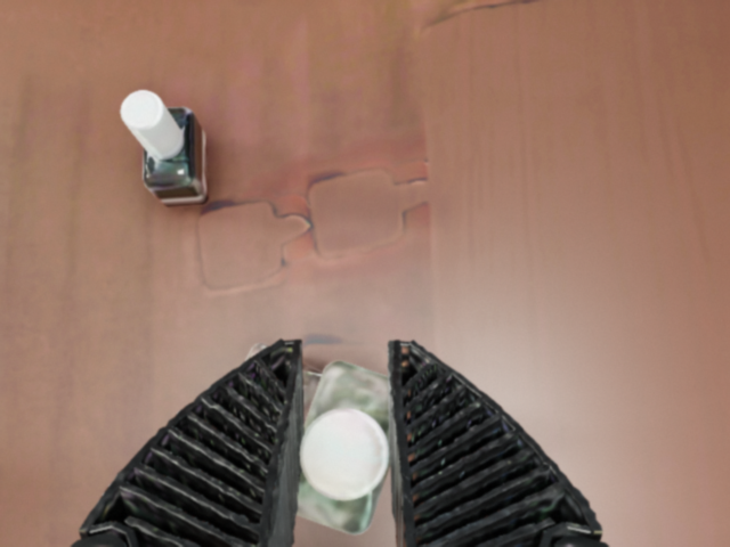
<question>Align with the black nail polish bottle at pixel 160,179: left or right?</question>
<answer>Left.</answer>
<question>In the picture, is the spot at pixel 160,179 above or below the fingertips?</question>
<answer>Above.</answer>
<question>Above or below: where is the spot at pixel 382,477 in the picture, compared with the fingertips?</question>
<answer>Below.</answer>
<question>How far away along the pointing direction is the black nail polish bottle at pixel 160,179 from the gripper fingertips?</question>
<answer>Around 16 centimeters.</answer>
